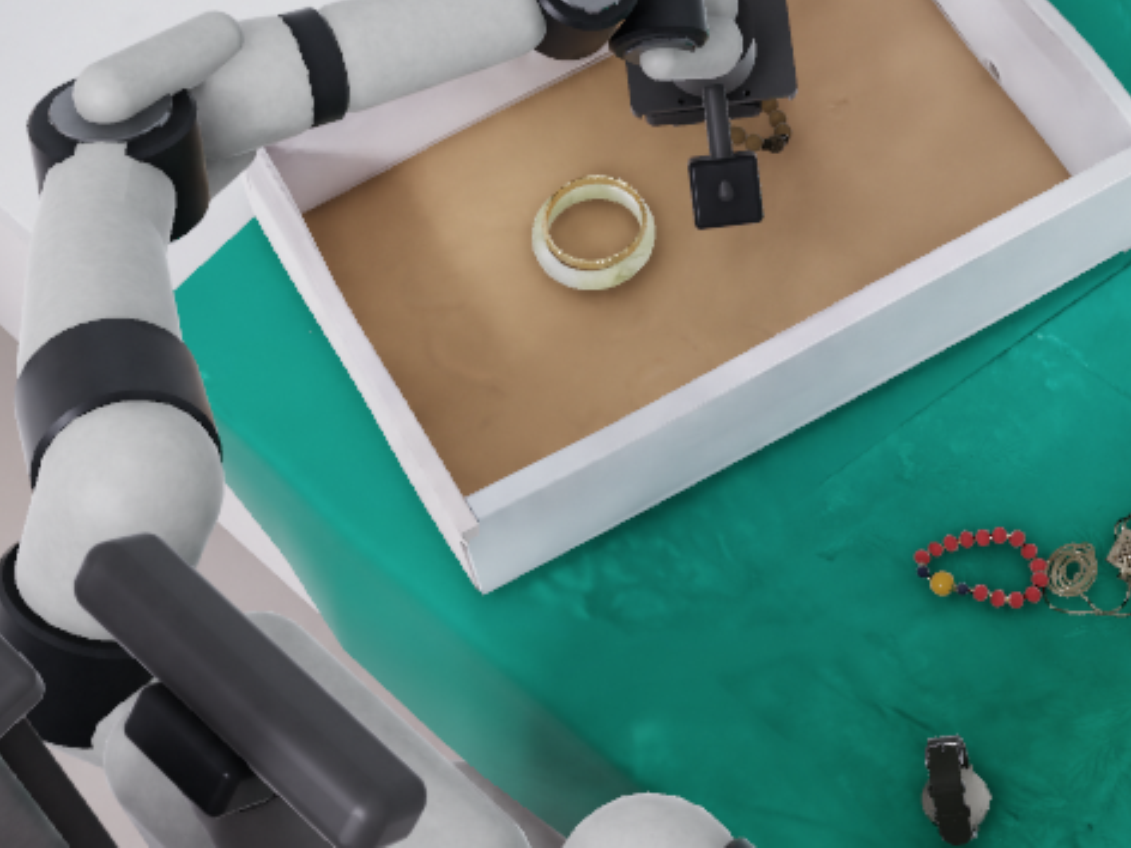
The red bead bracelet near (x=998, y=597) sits 1.8 metres from the camera.
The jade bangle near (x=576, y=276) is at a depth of 1.9 metres.
